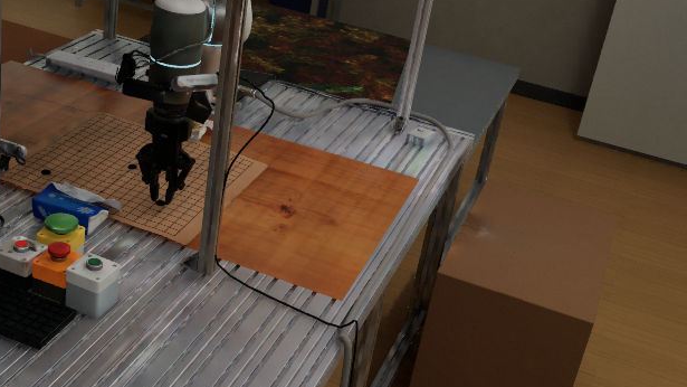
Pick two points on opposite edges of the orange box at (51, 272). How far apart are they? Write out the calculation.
Actual span ≈ 10.3 cm
Edges: (43, 296), (63, 242)
Span in pixels = sqrt((63 - 43)^2 + (296 - 242)^2) = 58 px
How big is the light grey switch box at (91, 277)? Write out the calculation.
Actual span ≈ 11.1 cm
Edges: (88, 316), (94, 253)
Span in pixels = sqrt((94 - 88)^2 + (316 - 253)^2) = 63 px
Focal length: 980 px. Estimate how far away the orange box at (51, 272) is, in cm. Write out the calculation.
Distance from the camera = focal length * actual span / span in pixels = 980 * 10.3 / 58 = 174.0 cm
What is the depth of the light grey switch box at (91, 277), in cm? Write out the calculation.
Distance from the camera = focal length * actual span / span in pixels = 980 * 11.1 / 63 = 172.7 cm
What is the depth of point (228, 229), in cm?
204.1
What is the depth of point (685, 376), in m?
3.072
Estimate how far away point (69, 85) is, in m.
2.620
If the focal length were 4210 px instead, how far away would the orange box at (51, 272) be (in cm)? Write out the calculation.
Distance from the camera = focal length * actual span / span in pixels = 4210 * 10.3 / 58 = 747.6 cm
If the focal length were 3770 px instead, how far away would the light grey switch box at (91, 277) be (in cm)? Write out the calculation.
Distance from the camera = focal length * actual span / span in pixels = 3770 * 11.1 / 63 = 664.2 cm
